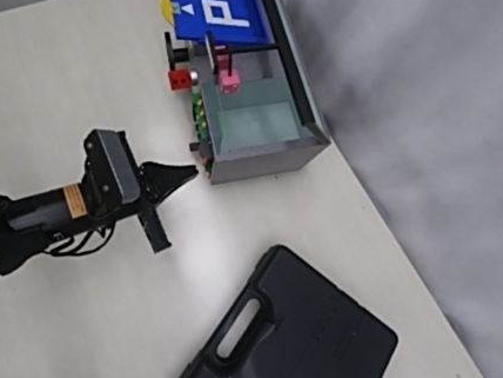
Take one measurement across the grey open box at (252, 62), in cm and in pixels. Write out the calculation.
Actual size ≈ 18.2 cm
Endpoints: (191, 84), (298, 47)
Size in the image = √((298 − 191)² + (84 − 47)²) = 113 px
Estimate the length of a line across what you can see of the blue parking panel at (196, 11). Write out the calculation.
Actual size ≈ 15.1 cm
Endpoints: (162, 9), (257, 16)
Size in the image = √((257 − 162)² + (16 − 9)²) = 95 px
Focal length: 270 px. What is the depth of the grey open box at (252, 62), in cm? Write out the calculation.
Distance from the camera = focal length × actual size ÷ size in the image = 270 × 18.2 ÷ 113 = 43.5 cm
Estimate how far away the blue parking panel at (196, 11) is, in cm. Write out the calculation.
Distance from the camera = focal length × actual size ÷ size in the image = 270 × 15.1 ÷ 95 = 42.9 cm
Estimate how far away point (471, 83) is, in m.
0.28
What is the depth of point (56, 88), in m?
0.51
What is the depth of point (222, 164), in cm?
37.1
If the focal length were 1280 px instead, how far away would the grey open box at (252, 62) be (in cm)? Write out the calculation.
Distance from the camera = focal length × actual size ÷ size in the image = 1280 × 18.2 ÷ 113 = 206.2 cm
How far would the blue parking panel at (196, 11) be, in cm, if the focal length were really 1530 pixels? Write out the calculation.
Distance from the camera = focal length × actual size ÷ size in the image = 1530 × 15.1 ÷ 95 = 243.2 cm
